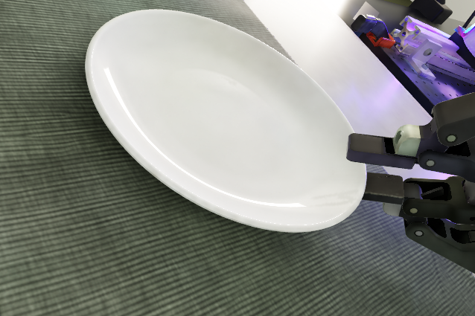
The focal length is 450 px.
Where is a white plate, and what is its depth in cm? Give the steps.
Position in the image: (298, 174)
Opposite edges: (95, 34), (356, 208)
Size in pixels = √((356 − 95)² + (208 − 34)²) = 314 px
Physical size ≈ 19.1 cm
Distance from the camera = focal length × physical size ÷ size in pixels = 450 × 19.1 ÷ 314 = 27.4 cm
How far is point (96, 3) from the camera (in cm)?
34.2
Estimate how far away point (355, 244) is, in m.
0.304
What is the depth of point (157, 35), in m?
0.323
